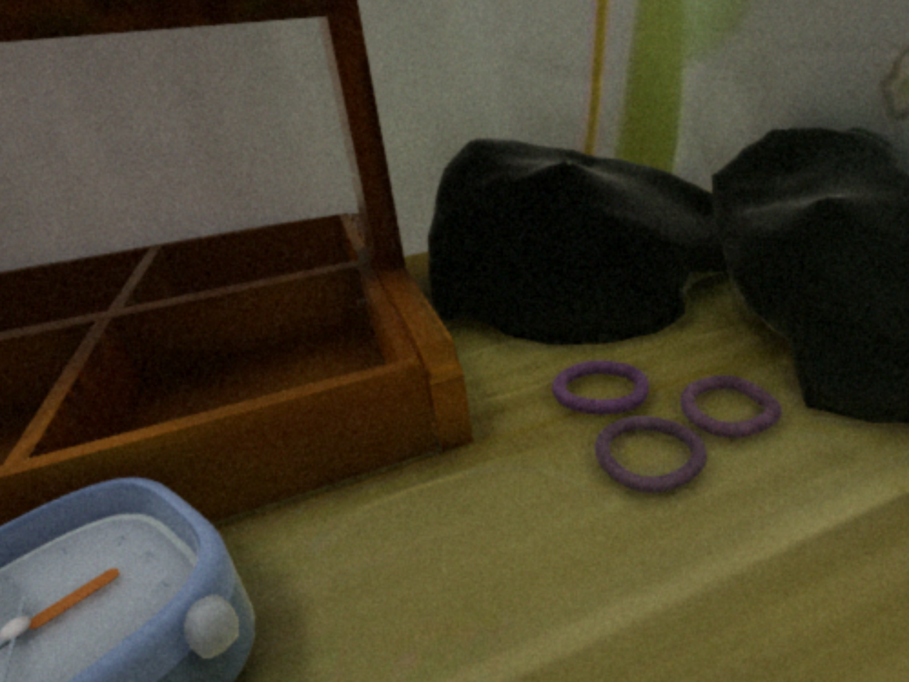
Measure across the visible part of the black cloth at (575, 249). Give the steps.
Actual span ~ 17.8 cm
Endpoints: (431, 222), (710, 276)
Span in pixels = sqrt((710 - 431)**2 + (276 - 222)**2) = 284 px
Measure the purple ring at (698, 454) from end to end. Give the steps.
Actual span ~ 4.1 cm
Endpoints: (596, 454), (706, 454)
Span in pixels = 706 - 596 = 110 px
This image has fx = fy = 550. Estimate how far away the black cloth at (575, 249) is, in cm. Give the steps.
Depth = focal length * actual span / span in pixels = 550 * 17.8 / 284 = 34.5 cm
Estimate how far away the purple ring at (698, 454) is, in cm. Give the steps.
Depth = focal length * actual span / span in pixels = 550 * 4.1 / 110 = 20.5 cm
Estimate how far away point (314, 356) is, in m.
0.30
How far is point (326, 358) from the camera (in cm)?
30.2
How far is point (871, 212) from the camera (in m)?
0.28
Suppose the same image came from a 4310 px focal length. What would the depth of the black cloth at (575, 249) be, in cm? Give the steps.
Depth = focal length * actual span / span in pixels = 4310 * 17.8 / 284 = 270.1 cm
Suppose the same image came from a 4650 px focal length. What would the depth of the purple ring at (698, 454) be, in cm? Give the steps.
Depth = focal length * actual span / span in pixels = 4650 * 4.1 / 110 = 173.3 cm
